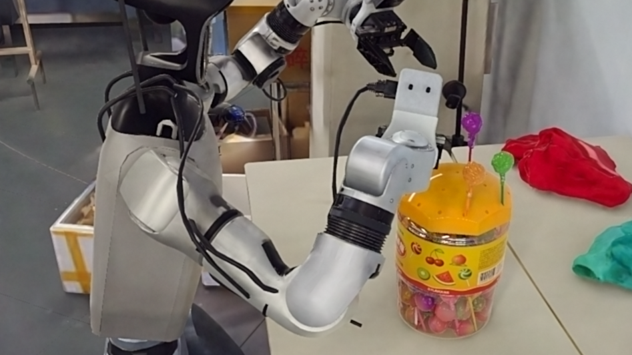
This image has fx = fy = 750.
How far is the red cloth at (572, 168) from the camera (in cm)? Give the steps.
Actual size: about 26.8 cm
Endpoints: (506, 140), (630, 194)
Apparent size = sqrt((630 - 506)^2 + (194 - 140)^2) = 135 px
Distance from the camera = focal length * actual size / apparent size = 750 * 26.8 / 135 = 148.9 cm
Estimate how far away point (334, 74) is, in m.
1.931
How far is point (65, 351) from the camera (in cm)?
214.4
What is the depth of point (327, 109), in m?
2.038
